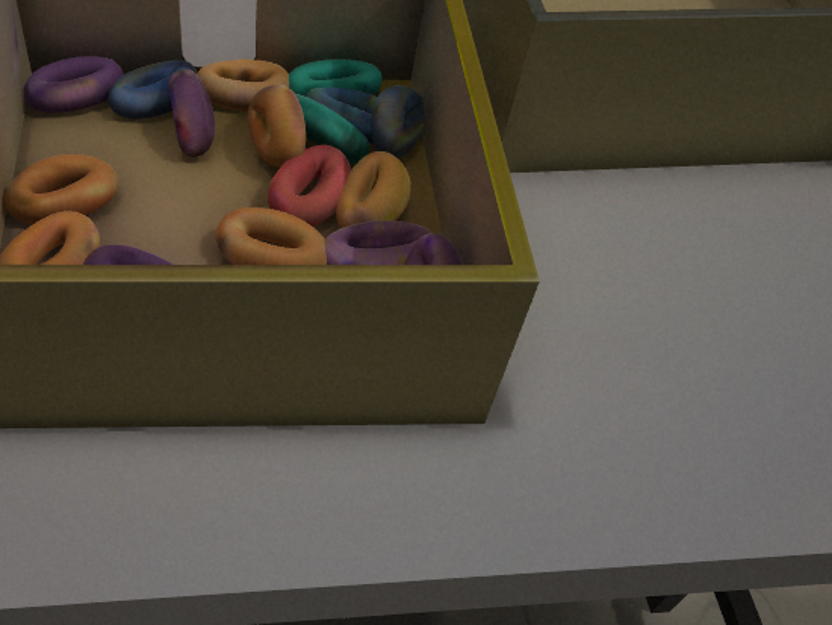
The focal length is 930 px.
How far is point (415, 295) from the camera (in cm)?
17.4
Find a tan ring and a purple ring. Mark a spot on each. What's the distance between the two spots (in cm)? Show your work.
Tan ring: at (388, 202), depth ≈ 22.6 cm
Purple ring: at (71, 94), depth ≈ 24.6 cm
Difference in the image plane ≈ 8.8 cm
Depth difference = 24.6 - 22.6 = 2.0 cm
Distance = √(difference in the image plane² + depth difference²) = √(8.8² + 2.0²) = 9.0 cm
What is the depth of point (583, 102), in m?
0.243
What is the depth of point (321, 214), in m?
0.226
